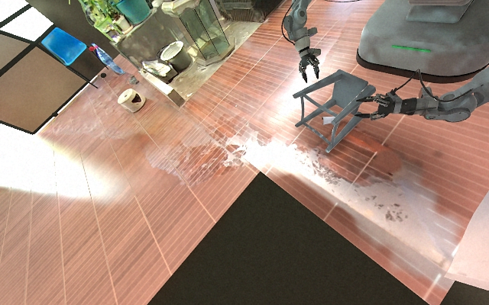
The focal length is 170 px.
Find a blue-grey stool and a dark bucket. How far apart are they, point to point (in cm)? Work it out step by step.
Blue-grey stool: pixel (348, 94), depth: about 94.3 cm
Dark bucket: pixel (176, 59), depth: about 184.6 cm
Difference across the image: about 152.3 cm
Depth difference = 184.6 - 94.3 = 90.3 cm
Total distance = sqrt(difference across the image^2 + depth difference^2) = sqrt(152.3^2 + 90.3^2) = 177.1 cm
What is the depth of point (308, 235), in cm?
83.7
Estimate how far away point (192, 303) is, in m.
0.898
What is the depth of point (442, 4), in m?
0.682
